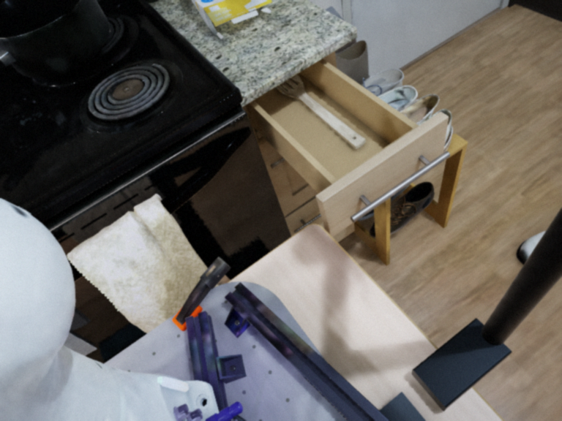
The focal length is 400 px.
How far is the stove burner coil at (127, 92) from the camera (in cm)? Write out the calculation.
True size ≈ 14.5 cm
Edges: (88, 102), (168, 83)
Apparent size = sqrt((168 - 88)^2 + (102 - 83)^2) = 82 px
Distance from the camera = focal length * true size / apparent size = 400 * 14.5 / 82 = 70.7 cm
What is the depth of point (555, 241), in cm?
27.2
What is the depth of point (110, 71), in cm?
75.7
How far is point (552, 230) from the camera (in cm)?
27.3
